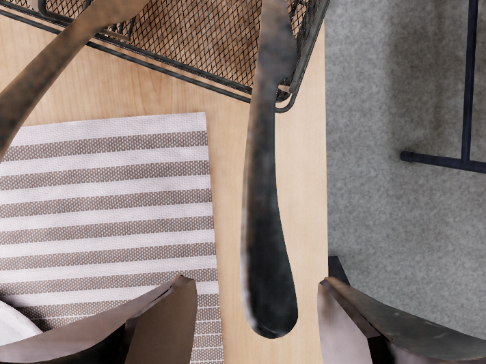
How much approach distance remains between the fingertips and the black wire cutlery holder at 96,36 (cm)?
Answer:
It's 12.1 centimeters.
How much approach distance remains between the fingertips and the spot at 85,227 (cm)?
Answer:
It's 16.4 centimeters.
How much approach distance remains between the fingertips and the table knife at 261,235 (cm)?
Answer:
It's 2.0 centimeters.
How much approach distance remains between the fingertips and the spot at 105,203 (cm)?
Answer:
It's 17.2 centimeters.
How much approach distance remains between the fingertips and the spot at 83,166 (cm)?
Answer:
It's 18.4 centimeters.
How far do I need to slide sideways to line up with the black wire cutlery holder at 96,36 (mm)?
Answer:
Roughly 77 millimeters to the left.
